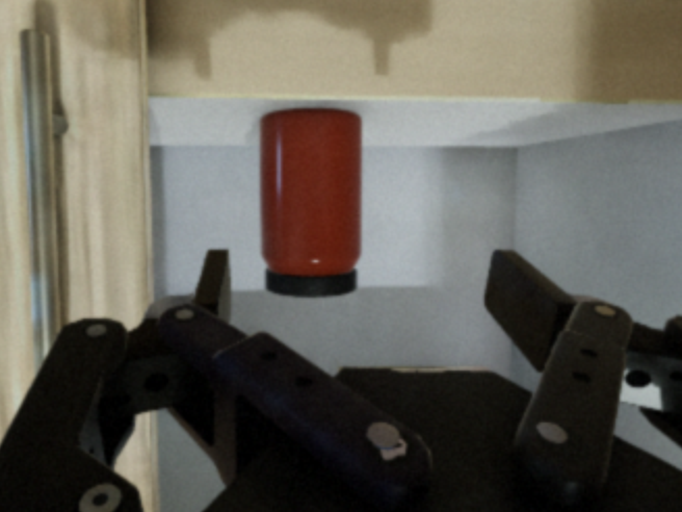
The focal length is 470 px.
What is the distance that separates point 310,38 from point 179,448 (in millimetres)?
379

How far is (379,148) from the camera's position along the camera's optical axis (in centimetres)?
56.2

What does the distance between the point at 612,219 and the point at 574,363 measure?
16.61 inches

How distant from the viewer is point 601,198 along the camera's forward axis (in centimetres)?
47.1

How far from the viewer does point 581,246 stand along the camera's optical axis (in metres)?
0.501

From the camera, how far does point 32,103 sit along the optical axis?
19.5 centimetres

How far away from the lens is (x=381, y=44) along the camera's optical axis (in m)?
0.274

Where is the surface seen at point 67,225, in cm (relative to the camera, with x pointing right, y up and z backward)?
(-14.7, 1.7, -23.5)

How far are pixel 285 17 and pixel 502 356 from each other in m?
0.510

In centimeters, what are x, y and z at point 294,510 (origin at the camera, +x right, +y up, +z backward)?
(-0.7, -3.5, -6.8)

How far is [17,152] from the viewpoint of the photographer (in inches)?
8.85

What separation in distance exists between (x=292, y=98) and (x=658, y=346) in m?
0.213

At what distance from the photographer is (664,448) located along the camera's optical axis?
42.3 cm

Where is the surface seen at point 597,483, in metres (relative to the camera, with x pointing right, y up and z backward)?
(0.034, -0.030, -0.071)

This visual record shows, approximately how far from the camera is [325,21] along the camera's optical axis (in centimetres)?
26.5

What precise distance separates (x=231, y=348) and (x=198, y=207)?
1.536 feet

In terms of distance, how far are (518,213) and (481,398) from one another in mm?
548

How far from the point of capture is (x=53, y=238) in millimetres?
209
